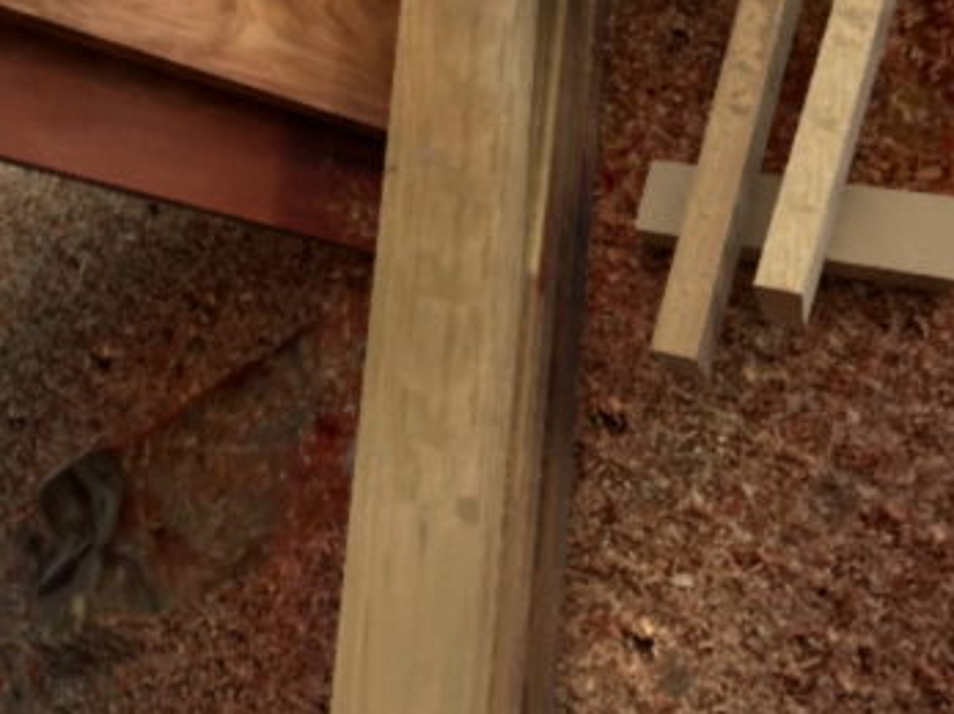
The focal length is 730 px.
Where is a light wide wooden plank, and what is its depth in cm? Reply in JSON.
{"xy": [446, 440], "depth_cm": 75.9}
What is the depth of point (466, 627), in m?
0.721
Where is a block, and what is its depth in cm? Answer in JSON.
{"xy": [916, 237], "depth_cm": 79.4}
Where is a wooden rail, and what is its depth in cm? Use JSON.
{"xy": [727, 218], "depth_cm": 71.5}
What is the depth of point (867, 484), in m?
0.827
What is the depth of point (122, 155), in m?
0.840
